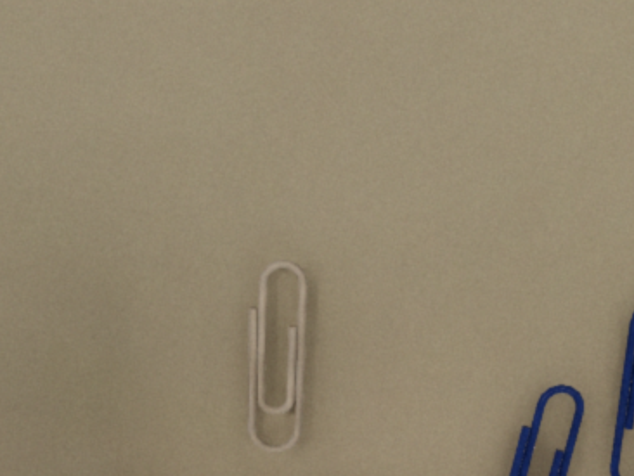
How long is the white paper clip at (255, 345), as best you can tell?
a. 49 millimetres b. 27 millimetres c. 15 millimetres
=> b. 27 millimetres
